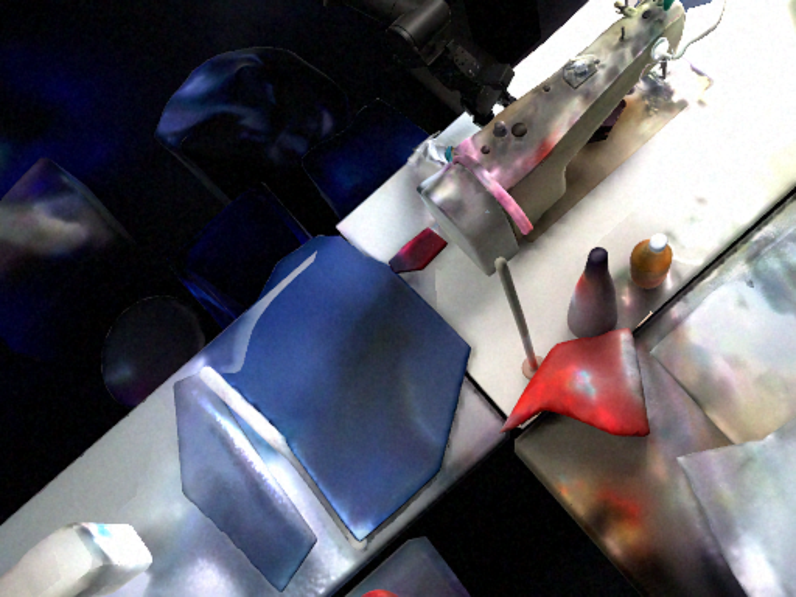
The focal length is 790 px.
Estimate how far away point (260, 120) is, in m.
2.10
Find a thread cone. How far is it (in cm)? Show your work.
Position in the image: (602, 305)
Edges: (572, 294), (615, 290)
Span in pixels = √((615 - 572)² + (294 - 290)²) = 43 px
Real span ≈ 7.8 cm
Depth = focal length · real span / span in pixels = 790 · 7.8 / 43 = 143.3 cm
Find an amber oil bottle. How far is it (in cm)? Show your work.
Position in the image: (653, 265)
Edges: (629, 259), (668, 269)
Span in pixels = √((668 - 629)² + (269 - 259)²) = 40 px
Real span ≈ 7.1 cm
Depth = focal length · real span / span in pixels = 790 · 7.1 / 40 = 140.2 cm
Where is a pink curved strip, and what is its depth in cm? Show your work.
Position in the image: (487, 182)
Edges: (457, 155), (533, 229)
Span in pixels = √((533 - 457)² + (229 - 155)²) = 106 px
Real span ≈ 20.0 cm
Depth = focal length · real span / span in pixels = 790 · 20.0 / 106 = 149.1 cm
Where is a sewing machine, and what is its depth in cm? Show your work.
Position in the image: (569, 112)
Edges: (448, 234), (682, 32)
Span in pixels = √((682 - 448)² + (234 - 32)²) = 309 px
Real span ≈ 60.0 cm
Depth = focal length · real span / span in pixels = 790 · 60.0 / 309 = 153.4 cm
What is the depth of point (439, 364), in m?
1.63
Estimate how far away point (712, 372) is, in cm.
152.3
